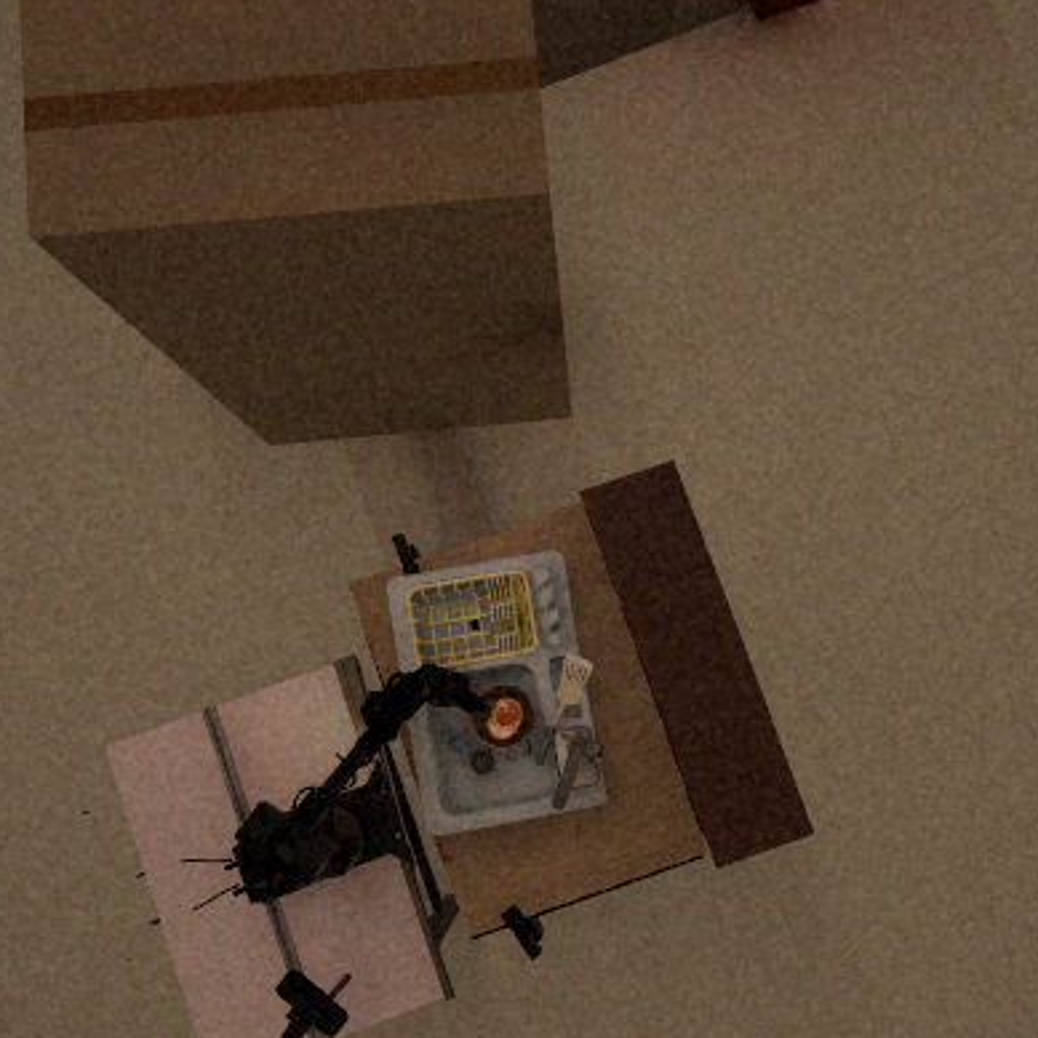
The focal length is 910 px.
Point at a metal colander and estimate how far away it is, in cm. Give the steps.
Location: (489, 695)
Endpoints: (484, 743), (516, 686)
Size in pixels = sqrt((516 - 484)**2 + (743 - 686)**2) = 65 px
Actual size ~ 9.9 cm
Depth = focal length * actual size / size in pixels = 910 * 9.9 / 65 = 138.6 cm
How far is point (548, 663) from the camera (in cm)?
136.4
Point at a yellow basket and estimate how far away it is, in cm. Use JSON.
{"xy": [513, 575], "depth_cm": 138.0}
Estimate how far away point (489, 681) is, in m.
1.417
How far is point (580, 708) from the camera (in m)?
1.382
